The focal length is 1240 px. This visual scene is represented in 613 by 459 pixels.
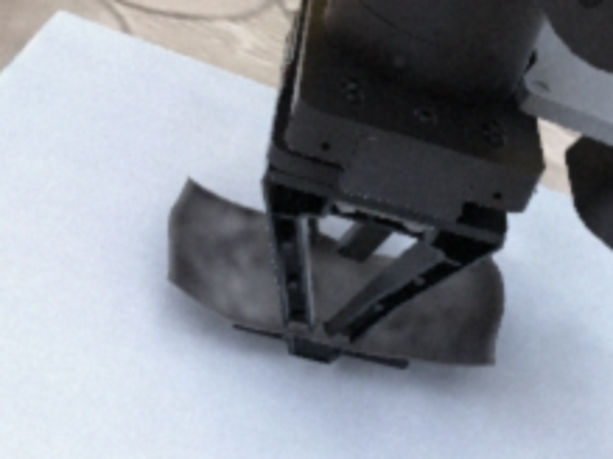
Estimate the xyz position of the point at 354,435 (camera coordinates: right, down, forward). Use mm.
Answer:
(14, 59, 362)

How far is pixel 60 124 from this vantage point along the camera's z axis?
0.44 m

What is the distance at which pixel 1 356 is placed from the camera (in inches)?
13.78

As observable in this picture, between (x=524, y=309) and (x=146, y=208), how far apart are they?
133 millimetres

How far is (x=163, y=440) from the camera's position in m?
0.34

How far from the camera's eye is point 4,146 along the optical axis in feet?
1.39

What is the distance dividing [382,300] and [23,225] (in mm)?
112

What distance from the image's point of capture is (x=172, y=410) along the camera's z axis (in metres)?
0.35

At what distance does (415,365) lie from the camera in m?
0.39

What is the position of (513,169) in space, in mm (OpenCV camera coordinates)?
(51, -15, 304)

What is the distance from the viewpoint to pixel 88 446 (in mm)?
334

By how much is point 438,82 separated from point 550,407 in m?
0.13

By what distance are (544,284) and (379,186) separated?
158mm

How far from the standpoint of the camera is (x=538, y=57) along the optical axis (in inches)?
13.34

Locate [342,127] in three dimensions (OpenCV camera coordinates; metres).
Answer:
(0.009, -0.025, 0.300)

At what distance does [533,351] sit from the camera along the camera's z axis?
41.5 centimetres
